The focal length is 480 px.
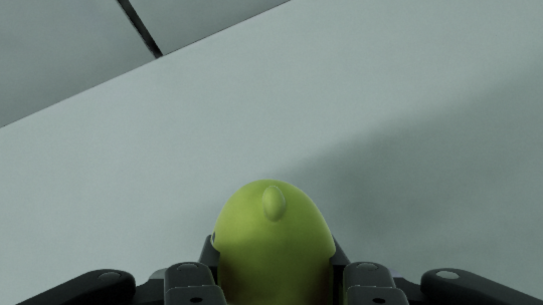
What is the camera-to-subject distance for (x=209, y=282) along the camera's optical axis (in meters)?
0.108

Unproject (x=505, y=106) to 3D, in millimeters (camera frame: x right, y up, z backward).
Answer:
(168, 33, -356)

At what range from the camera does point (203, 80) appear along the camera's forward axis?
0.388 metres

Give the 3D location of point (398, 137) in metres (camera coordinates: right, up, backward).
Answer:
(0.093, 0.010, -0.356)

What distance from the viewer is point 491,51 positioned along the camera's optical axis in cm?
37.0

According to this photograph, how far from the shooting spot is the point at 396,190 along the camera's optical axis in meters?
0.344

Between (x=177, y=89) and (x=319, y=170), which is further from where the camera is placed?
(x=177, y=89)

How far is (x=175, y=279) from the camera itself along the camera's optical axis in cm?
11.0

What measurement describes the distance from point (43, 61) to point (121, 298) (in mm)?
296

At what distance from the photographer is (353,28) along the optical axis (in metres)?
0.389

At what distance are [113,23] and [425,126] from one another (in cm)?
24.0

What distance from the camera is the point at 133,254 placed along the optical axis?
348mm

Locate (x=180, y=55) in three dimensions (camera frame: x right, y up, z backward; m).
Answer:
(-0.076, 0.080, -0.398)

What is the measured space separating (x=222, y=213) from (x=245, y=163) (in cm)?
21.6

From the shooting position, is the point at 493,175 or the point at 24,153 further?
the point at 24,153

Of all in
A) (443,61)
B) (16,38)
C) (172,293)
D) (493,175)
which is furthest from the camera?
(443,61)

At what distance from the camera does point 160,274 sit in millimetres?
128

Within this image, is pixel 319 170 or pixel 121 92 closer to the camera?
pixel 319 170

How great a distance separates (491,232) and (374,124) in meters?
0.109

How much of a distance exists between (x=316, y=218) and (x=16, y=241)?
311mm

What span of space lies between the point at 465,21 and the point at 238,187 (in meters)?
0.216

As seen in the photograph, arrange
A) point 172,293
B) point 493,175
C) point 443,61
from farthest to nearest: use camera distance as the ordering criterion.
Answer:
1. point 443,61
2. point 493,175
3. point 172,293

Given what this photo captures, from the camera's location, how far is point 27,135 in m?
0.389
